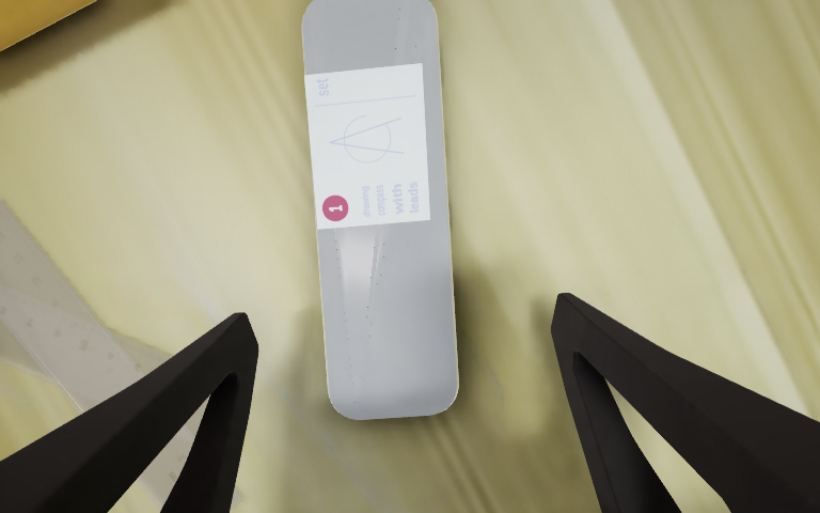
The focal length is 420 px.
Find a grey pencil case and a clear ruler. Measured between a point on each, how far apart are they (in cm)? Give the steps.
Grey pencil case: at (403, 259), depth ~ 13.4 cm
Clear ruler: at (33, 266), depth ~ 14.7 cm
Difference across the image ~ 13.0 cm
Depth difference = 14.7 - 13.4 = 1.3 cm
Total distance = sqrt(difference across the image**2 + depth difference**2) = sqrt(13.0**2 + 1.3**2) = 13.1 cm
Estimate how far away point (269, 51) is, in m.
0.148
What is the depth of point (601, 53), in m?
0.149
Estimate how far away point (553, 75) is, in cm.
14.9
